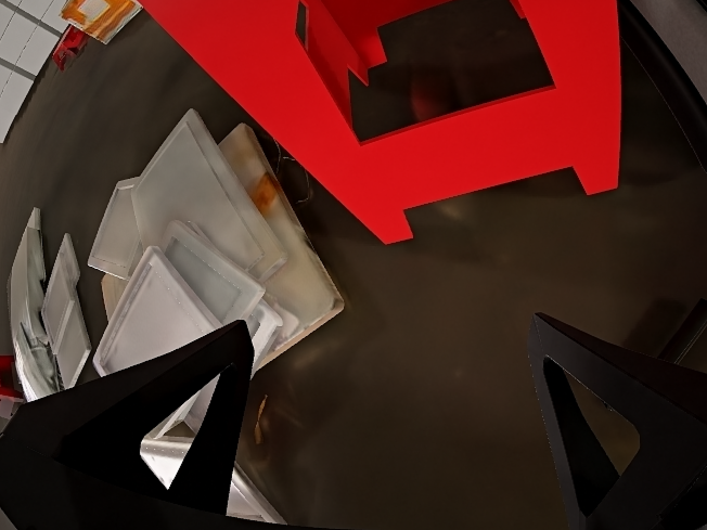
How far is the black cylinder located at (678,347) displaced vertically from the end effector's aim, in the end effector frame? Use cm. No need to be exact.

20 down

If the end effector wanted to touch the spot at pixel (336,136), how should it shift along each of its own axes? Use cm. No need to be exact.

4 to the left, 2 up, 22 forward

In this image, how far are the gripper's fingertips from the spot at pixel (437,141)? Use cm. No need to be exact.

24

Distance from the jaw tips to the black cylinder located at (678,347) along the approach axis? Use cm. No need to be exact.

17

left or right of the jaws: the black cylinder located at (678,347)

right

